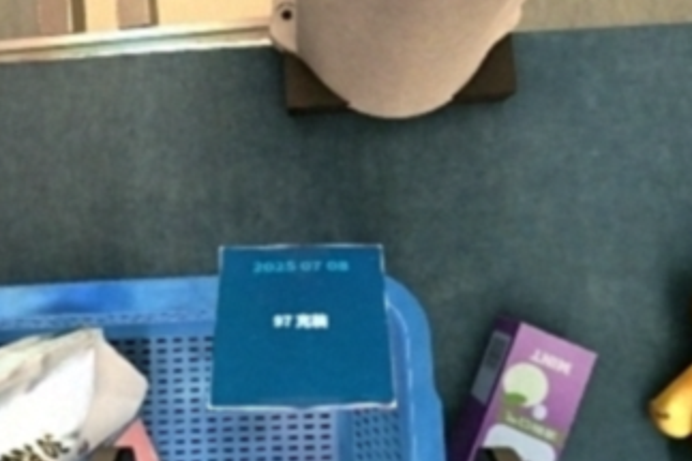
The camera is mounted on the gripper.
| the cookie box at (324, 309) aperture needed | 5 cm |
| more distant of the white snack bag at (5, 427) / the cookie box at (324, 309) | The white snack bag |
